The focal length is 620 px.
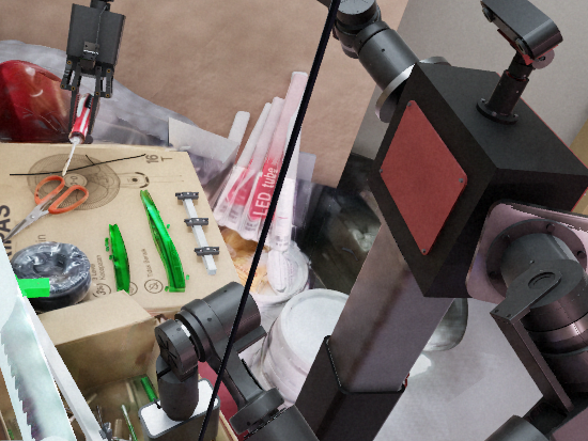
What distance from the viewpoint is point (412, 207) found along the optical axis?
1.081 metres

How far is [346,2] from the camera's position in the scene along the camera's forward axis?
1.233 metres

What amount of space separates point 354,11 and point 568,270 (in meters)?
0.732

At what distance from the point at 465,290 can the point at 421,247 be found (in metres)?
0.102

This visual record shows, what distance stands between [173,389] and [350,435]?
2.906 feet

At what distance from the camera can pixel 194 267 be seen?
1.245 metres

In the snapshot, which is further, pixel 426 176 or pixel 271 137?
pixel 271 137

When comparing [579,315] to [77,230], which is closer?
[579,315]

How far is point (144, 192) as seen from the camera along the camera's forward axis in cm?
136.4

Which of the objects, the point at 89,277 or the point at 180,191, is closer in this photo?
the point at 89,277

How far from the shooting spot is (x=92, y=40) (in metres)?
1.130

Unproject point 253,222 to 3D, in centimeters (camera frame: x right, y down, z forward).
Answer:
(-12.9, 0.7, 200.0)

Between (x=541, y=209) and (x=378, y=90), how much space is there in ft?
5.890

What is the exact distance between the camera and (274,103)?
1.904 metres

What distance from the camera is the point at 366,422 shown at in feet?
4.714

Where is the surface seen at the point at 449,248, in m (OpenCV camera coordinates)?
(0.238, 0.042, 0.977)

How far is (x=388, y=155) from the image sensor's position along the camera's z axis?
117.0cm
